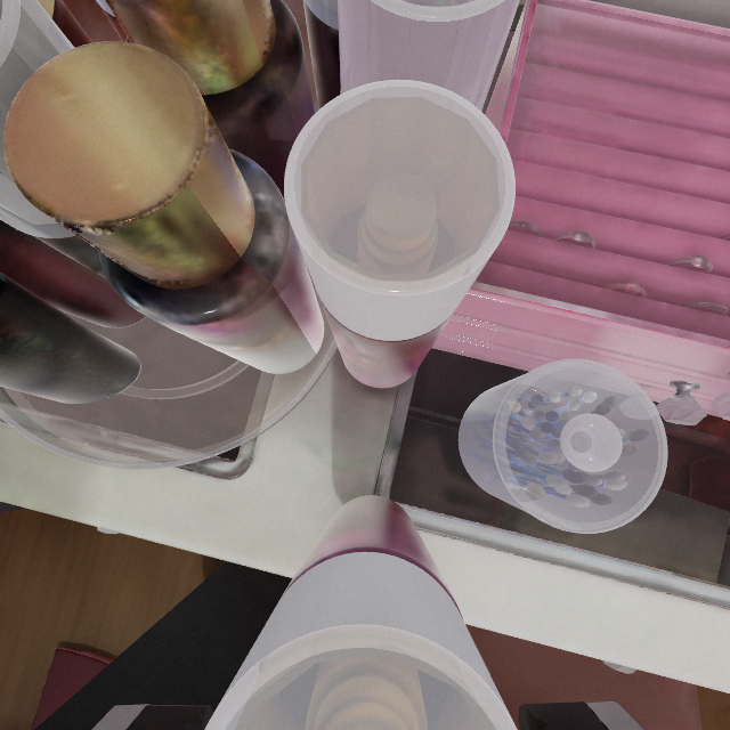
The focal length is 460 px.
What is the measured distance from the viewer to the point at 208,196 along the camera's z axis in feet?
0.312

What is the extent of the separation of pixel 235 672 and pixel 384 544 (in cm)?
59.5

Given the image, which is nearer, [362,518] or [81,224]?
[81,224]

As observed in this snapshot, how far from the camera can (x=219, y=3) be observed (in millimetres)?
106

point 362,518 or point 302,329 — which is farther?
point 302,329

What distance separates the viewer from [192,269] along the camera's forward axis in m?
0.112

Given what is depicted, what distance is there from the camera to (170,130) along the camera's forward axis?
87 mm

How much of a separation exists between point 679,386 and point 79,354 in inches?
10.65

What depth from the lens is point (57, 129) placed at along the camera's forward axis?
87mm

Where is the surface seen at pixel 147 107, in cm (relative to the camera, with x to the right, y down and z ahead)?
(-4.2, -4.9, 8.8)

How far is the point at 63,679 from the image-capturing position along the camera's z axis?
0.927 m

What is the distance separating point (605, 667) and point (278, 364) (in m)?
0.584

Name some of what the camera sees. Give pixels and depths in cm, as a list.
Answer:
- white capped bottle (406, 354): 16.3 cm
- black bottle (43, 368): 19.5 cm

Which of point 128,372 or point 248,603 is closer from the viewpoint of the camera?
point 128,372

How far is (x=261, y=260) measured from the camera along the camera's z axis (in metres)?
0.127

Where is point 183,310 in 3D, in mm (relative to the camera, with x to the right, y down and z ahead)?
(-50, -15, 125)

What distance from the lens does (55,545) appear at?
0.983m
